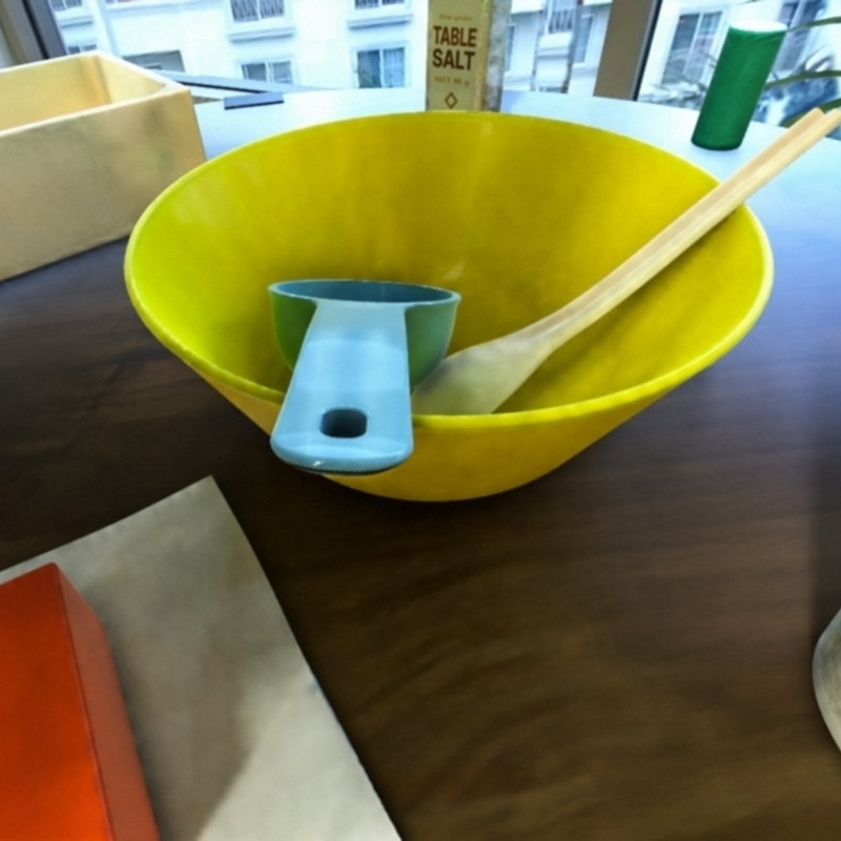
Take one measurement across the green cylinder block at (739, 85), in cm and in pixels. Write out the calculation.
Real size ≈ 2.9 cm
Edges: (712, 75), (761, 93)
Apparent size = √((761 − 712)² + (93 − 75)²) = 52 px
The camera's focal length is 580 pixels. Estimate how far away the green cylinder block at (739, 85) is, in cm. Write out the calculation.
Distance = focal length × real size ÷ apparent size = 580 × 2.9 ÷ 52 = 32.3 cm
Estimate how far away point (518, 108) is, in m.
0.430
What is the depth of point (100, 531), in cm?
17.2
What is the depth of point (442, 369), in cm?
17.9
